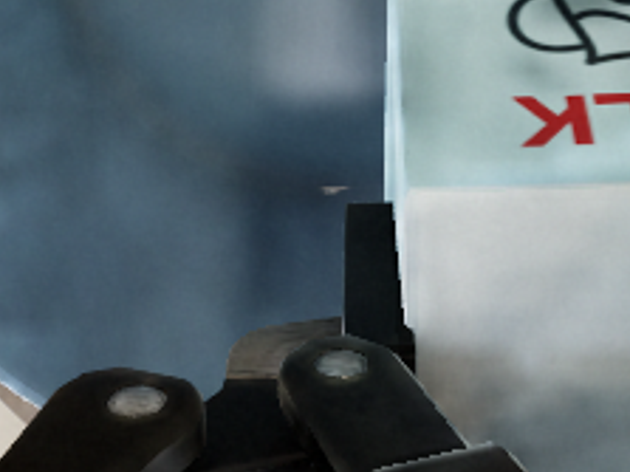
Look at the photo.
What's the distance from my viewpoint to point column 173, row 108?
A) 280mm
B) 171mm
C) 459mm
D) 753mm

A

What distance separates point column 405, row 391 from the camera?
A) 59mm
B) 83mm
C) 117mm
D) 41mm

C

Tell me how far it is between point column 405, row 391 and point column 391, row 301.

23mm.

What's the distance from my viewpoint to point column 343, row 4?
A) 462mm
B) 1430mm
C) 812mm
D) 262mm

D

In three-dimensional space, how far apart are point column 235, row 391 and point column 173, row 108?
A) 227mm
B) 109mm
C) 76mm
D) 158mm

D

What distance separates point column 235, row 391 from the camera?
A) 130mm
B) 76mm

A

